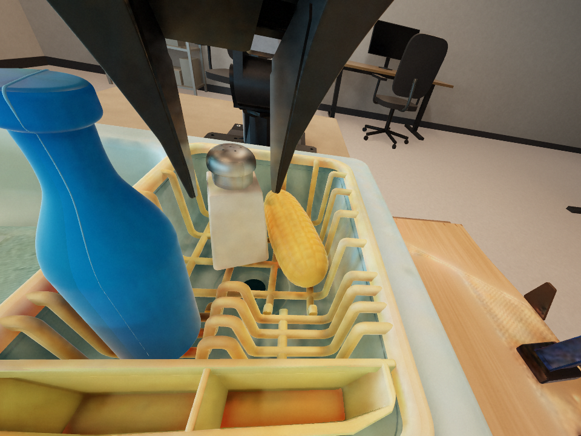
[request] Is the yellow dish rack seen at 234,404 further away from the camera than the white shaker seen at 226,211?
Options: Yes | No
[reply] No
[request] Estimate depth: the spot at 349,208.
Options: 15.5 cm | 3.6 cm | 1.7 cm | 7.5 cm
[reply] 15.5 cm
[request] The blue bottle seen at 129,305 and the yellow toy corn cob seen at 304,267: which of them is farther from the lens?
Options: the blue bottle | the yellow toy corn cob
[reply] the yellow toy corn cob
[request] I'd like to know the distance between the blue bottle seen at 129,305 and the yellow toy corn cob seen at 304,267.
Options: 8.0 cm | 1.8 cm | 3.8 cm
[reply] 8.0 cm
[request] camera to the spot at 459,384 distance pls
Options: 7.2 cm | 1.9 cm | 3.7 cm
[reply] 7.2 cm
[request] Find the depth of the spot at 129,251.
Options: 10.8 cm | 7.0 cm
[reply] 7.0 cm
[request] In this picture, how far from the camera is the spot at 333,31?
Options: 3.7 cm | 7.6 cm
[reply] 7.6 cm
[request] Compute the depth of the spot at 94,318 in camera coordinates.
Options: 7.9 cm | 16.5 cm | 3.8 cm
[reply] 7.9 cm
